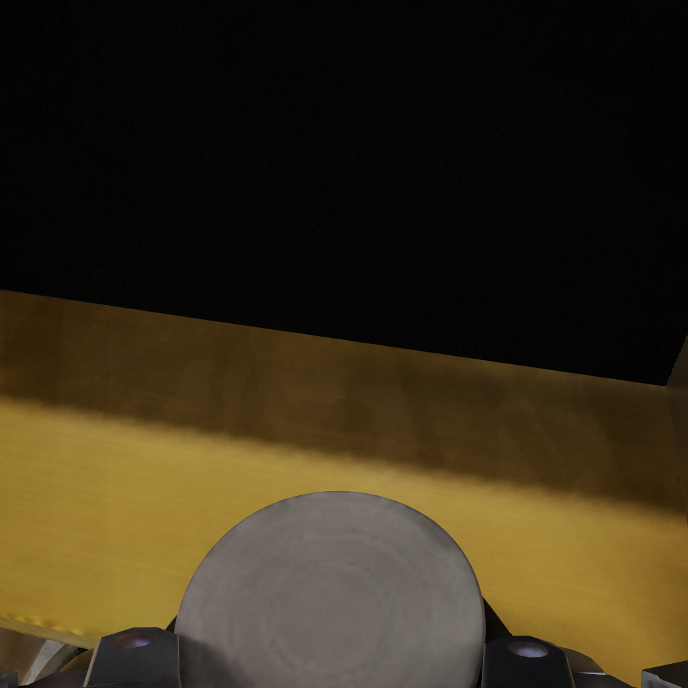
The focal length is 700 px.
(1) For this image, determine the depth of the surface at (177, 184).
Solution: ~25.0 cm.
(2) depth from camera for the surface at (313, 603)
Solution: ~9.8 cm.
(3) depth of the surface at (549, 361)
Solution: ~26.4 cm.
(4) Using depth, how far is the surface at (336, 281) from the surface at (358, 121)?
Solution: ~6.4 cm.
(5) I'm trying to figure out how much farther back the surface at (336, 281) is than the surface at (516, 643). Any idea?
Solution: ~17.6 cm.
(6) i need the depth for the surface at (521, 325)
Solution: ~25.6 cm.
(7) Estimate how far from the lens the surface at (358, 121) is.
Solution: ~21.8 cm.
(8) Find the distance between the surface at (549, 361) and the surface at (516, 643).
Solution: ~18.9 cm.
